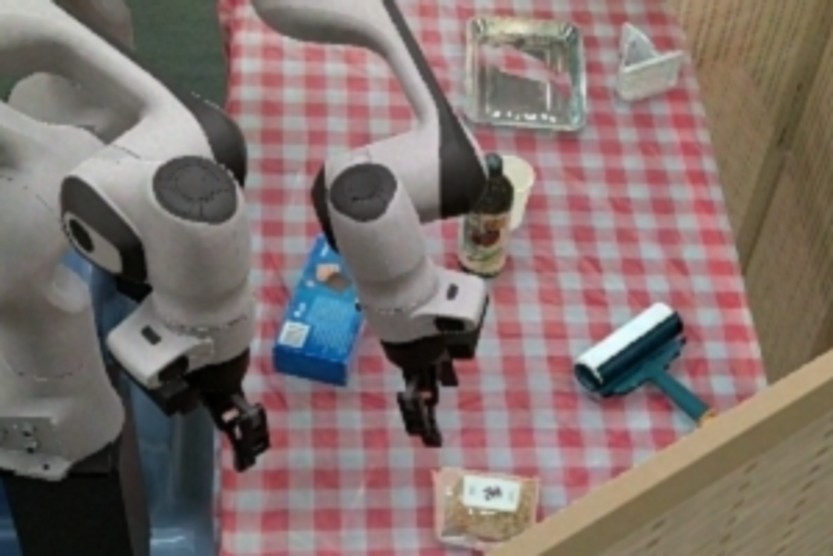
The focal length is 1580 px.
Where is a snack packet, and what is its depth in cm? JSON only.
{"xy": [481, 526], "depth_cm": 186.4}
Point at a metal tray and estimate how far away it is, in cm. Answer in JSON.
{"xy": [565, 43], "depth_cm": 247.4}
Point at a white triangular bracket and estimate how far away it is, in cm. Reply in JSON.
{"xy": [662, 68], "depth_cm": 238.5}
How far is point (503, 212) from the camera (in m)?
2.057
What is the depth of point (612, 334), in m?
2.072
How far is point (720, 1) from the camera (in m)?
3.016
